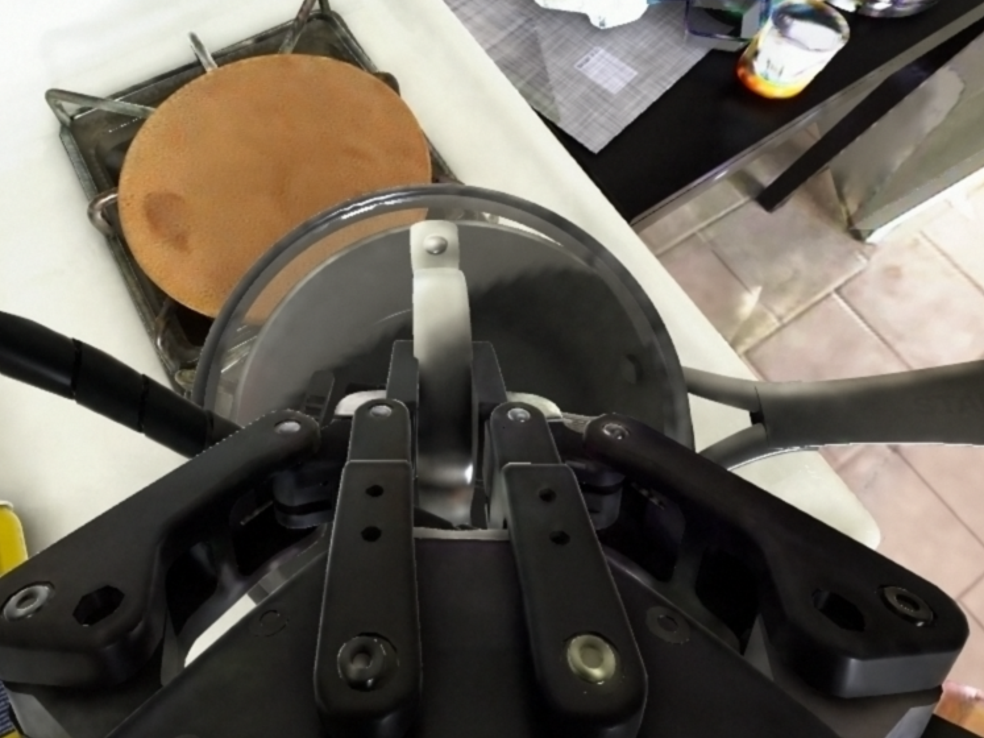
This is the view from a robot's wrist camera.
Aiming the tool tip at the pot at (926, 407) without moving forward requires 0.155 metres to the right and 0.017 metres down.
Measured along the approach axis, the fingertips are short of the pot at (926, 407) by 0.006 metres.
